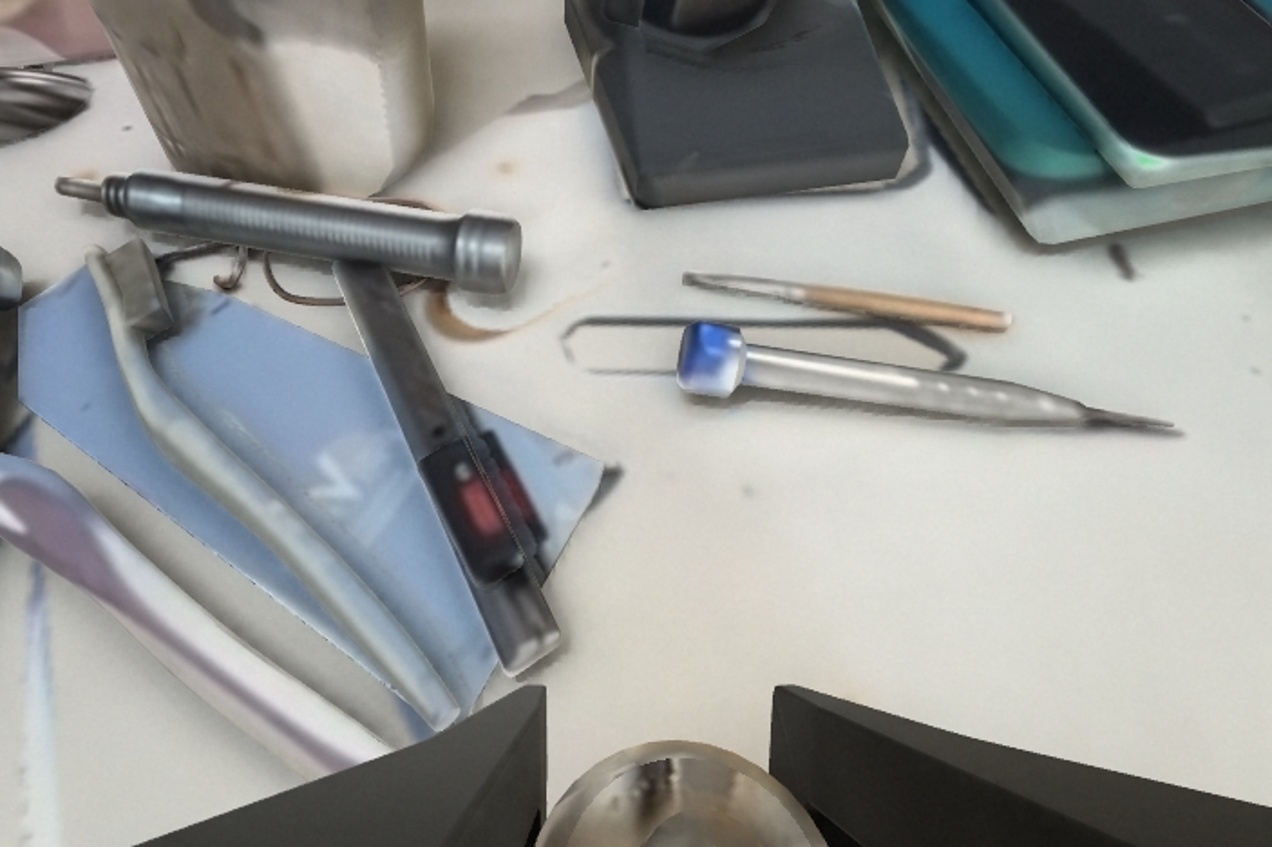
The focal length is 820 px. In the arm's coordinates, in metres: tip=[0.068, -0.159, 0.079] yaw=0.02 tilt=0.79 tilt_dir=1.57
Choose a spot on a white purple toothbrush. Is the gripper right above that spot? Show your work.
White purple toothbrush: pixel (44, 505)
Going straight down, the gripper lands at: (621, 826)
Offset right in the image ~ -0.114 m
Offset up in the image ~ 0.055 m
Image right, in the arm's axes = (cos(yaw), sin(yaw)) = (cos(0.02), sin(0.02)) = (1.000, 0.020)
Image up, in the arm's axes = (-sin(yaw), cos(yaw)) = (-0.020, 1.000)
Move = offset right * image right + offset up * image up = -0.114 * (1.000, 0.020) + 0.055 * (-0.020, 1.000) = (-0.115, 0.053) m
New position = tip + move = (0.068, -0.159) + (-0.115, 0.053) = (-0.047, -0.106) m
Length of the move = sqrt((-0.115)**2 + 0.053**2) = 0.127 m
Lined up (within 0.02 m)? 0.127 >= 0.02, so no
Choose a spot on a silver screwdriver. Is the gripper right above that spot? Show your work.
Silver screwdriver: pixel (715, 362)
Going straight down, the gripper lands at: (621, 826)
Offset right in the image ~ 0.024 m
Offset up in the image ~ 0.097 m
Image right, in the arm's axes = (cos(yaw), sin(yaw)) = (cos(0.02), sin(0.02)) = (1.000, 0.020)
Image up, in the arm's axes = (-sin(yaw), cos(yaw)) = (-0.020, 1.000)
Move = offset right * image right + offset up * image up = 0.024 * (1.000, 0.020) + 0.097 * (-0.020, 1.000) = (0.022, 0.097) m
New position = tip + move = (0.068, -0.159) + (0.022, 0.097) = (0.090, -0.062) m
Length of the move = sqrt(0.022**2 + 0.097**2) = 0.099 m
Lined up (within 0.02 m)? 0.099 >= 0.02, so no
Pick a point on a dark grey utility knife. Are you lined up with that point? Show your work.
Dark grey utility knife: pixel (514, 625)
Going straight down, the gripper lands at: (621, 826)
Offset right in the image ~ -0.020 m
Offset up in the image ~ 0.034 m
Image right, in the arm's axes = (cos(yaw), sin(yaw)) = (cos(0.02), sin(0.02)) = (1.000, 0.020)
Image up, in the arm's axes = (-sin(yaw), cos(yaw)) = (-0.020, 1.000)
Move = offset right * image right + offset up * image up = -0.020 * (1.000, 0.020) + 0.034 * (-0.020, 1.000) = (-0.021, 0.034) m
New position = tip + move = (0.068, -0.159) + (-0.021, 0.034) = (0.047, -0.125) m
Length of the move = sqrt((-0.021)**2 + 0.034**2) = 0.040 m
Lined up (within 0.02 m)? 0.040 >= 0.02, so no
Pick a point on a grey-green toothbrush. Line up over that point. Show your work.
Grey-green toothbrush: pixel (319, 574)
Going straight down, the gripper lands at: (621, 826)
Offset right in the image ~ -0.059 m
Offset up in the image ~ 0.043 m
Image right, in the arm's axes = (cos(yaw), sin(yaw)) = (cos(0.02), sin(0.02)) = (1.000, 0.020)
Image up, in the arm's axes = (-sin(yaw), cos(yaw)) = (-0.020, 1.000)
Move = offset right * image right + offset up * image up = -0.059 * (1.000, 0.020) + 0.043 * (-0.020, 1.000) = (-0.060, 0.042) m
New position = tip + move = (0.068, -0.159) + (-0.060, 0.042) = (0.008, -0.117) m
Length of the move = sqrt((-0.060)**2 + 0.042**2) = 0.073 m
Lined up before moving (within 0.02 m)? 0.073 >= 0.02, so no
